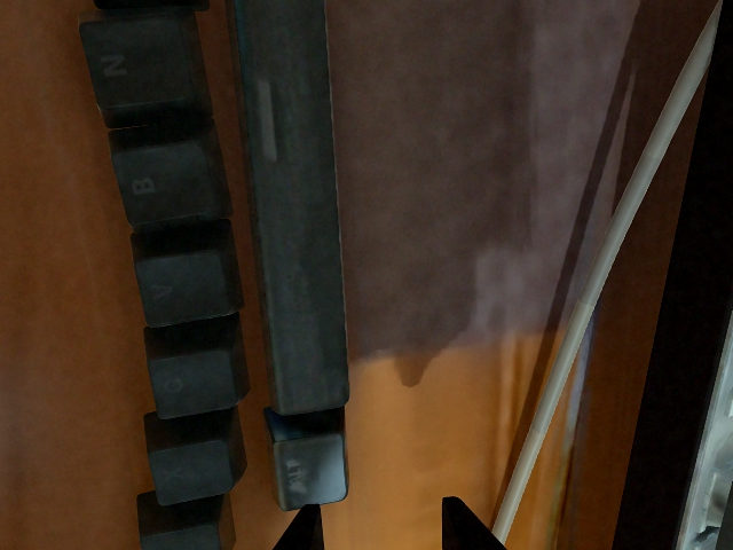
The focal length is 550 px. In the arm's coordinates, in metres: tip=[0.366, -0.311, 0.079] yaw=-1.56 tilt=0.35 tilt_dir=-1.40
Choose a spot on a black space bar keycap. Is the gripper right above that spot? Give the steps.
Black space bar keycap: pixel (275, 30)
Going straight down, the gripper lands at: (347, 467)
Error right in the picture ≈ -0.008 m
Error up in the picture ≈ 0.089 m
Picture right, in the arm's axes = (cos(yaw), sin(yaw)) = (cos(-1.56), sin(-1.56)) = (0.011, -1.000)
Picture up, in the arm's axes = (-sin(yaw), cos(yaw)) = (1.000, 0.011)
Move = error right × picture right + error up × picture up = -0.008 × (0.011, -1.000) + 0.089 × (1.000, 0.011) = (0.089, 0.009) m
Goal = tip + move = (0.366, -0.311) + (0.089, 0.009) = (0.455, -0.302) m
Distance to move = √(0.089² + 0.009²) = 0.089 m
Lined up (within 0.02 m)? 0.089 ≥ 0.02, so no
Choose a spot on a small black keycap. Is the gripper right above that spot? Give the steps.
Small black keycap: pixel (134, 46)
Going straight down, the gripper lands at: (347, 467)
Error right in the picture ≈ -0.030 m
Error up in the picture ≈ 0.086 m
Picture right, in the arm's axes = (cos(yaw), sin(yaw)) = (cos(-1.56), sin(-1.56)) = (0.011, -1.000)
Picture up, in the arm's axes = (-sin(yaw), cos(yaw)) = (1.000, 0.011)
Move = error right × picture right + error up × picture up = -0.030 × (0.011, -1.000) + 0.086 × (1.000, 0.011) = (0.086, 0.031) m
Goal = tip + move = (0.366, -0.311) + (0.086, 0.031) = (0.452, -0.280) m
Distance to move = √(0.086² + 0.031²) = 0.091 m
Lined up (within 0.02 m)? 0.091 ≥ 0.02, so no
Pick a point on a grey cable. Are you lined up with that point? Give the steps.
Grey cable: pixel (609, 243)
Going straight down, the gripper lands at: (347, 467)
Error right in the picture ≈ 0.063 m
Error up in the picture ≈ 0.044 m
Picture right, in the arm's axes = (cos(yaw), sin(yaw)) = (cos(-1.56), sin(-1.56)) = (0.011, -1.000)
Picture up, in the arm's axes = (-sin(yaw), cos(yaw)) = (1.000, 0.011)
Move = error right × picture right + error up × picture up = 0.063 × (0.011, -1.000) + 0.044 × (1.000, 0.011) = (0.045, -0.063) m
Goal = tip + move = (0.366, -0.311) + (0.045, -0.063) = (0.411, -0.374) m
Distance to move = √(0.045² + (-0.063)²) = 0.077 m
Lined up (within 0.02 m)? 0.077 ≥ 0.02, so no
